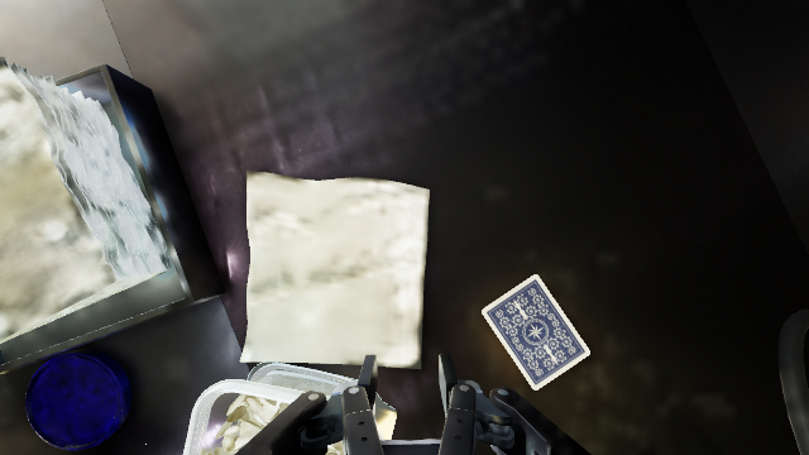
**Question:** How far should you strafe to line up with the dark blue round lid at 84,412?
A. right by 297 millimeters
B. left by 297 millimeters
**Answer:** B.

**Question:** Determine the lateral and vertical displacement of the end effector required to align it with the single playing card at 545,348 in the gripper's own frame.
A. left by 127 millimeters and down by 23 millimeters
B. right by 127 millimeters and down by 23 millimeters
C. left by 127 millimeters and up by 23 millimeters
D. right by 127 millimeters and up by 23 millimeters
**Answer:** B.

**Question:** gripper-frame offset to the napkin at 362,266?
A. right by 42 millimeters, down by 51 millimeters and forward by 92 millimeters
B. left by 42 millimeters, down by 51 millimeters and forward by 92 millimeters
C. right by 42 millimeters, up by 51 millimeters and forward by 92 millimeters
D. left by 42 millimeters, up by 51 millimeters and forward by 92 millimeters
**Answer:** D.

